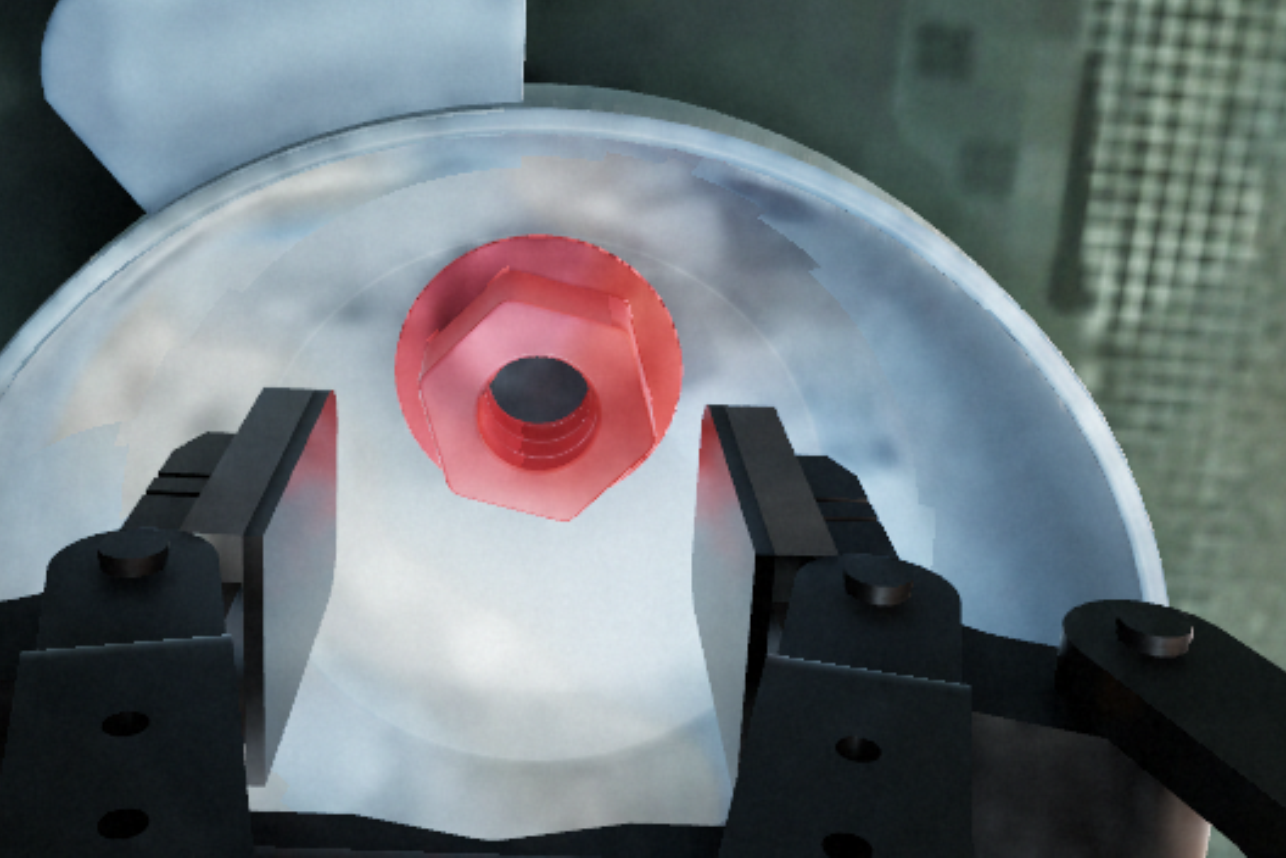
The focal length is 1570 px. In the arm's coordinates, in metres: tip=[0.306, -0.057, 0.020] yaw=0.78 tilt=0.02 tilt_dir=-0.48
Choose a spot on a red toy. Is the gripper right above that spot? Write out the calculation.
Red toy: pixel (571, 291)
Going straight down, the gripper lands at: (520, 397)
Offset right in the picture ≈ 0.005 m
Offset up in the picture ≈ 0.015 m
Picture right, in the arm's axes = (cos(yaw), sin(yaw)) = (cos(0.78), sin(0.78)) = (0.711, 0.703)
Picture up, in the arm's axes = (-sin(yaw), cos(yaw)) = (-0.703, 0.711)
Move = offset right · picture right + offset up · picture up = 0.005 · (0.711, 0.703) + 0.015 · (-0.703, 0.711) = (-0.007, 0.014) m
New position = tip + move = (0.306, -0.057) + (-0.007, 0.014) = (0.299, -0.043) m
Distance to move = √((-0.007)² + 0.014²) = 0.016 m
Lined up (within 0.02 m)? 0.016 < 0.02, so yes
